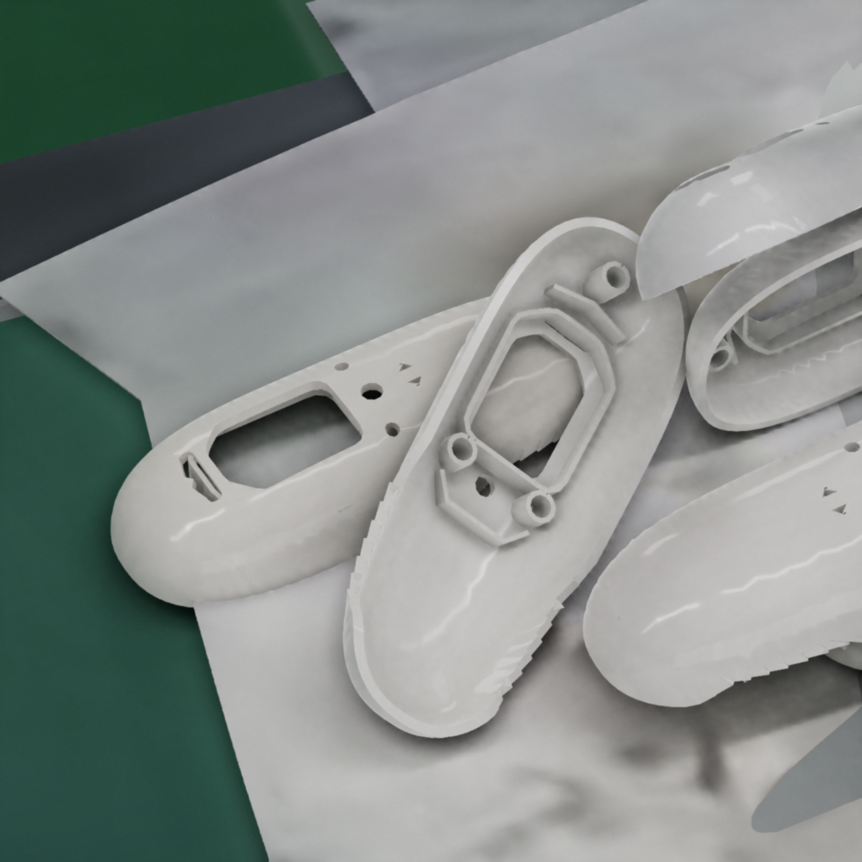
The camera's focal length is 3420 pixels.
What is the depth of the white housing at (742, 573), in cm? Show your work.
Physical size ≈ 3.2 cm
Endpoints: (705, 494), (786, 668)
Size in the image = √((786 - 705)² + (668 - 494)²) = 192 px
Distance from the camera = focal length · physical size / size in the image = 3420 · 3.2 / 192 = 57.0 cm
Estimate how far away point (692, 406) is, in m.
0.603
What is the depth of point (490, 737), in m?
0.554
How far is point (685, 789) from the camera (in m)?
0.549
